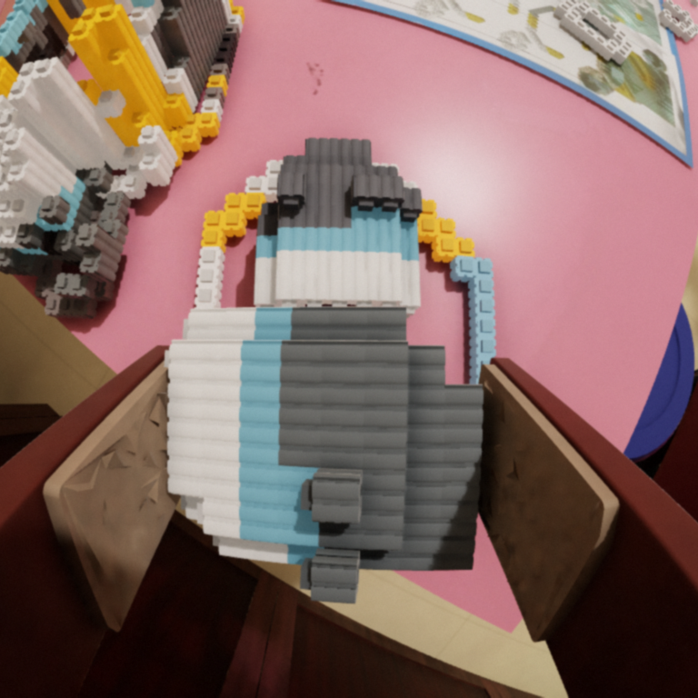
the white ring near 617,44 lateral displacement from the jaws (cm): 13 to the right
end effector to the big multicolour block model near 33,176 axial (cm): 3
left-right and up-down from the gripper's centerline to the big multicolour block model near 33,176 (cm): 8 to the left, 5 up
the white open block ring near 682,29 left/right of gripper: right
axial distance tip to the white ring near 617,44 (cm): 11
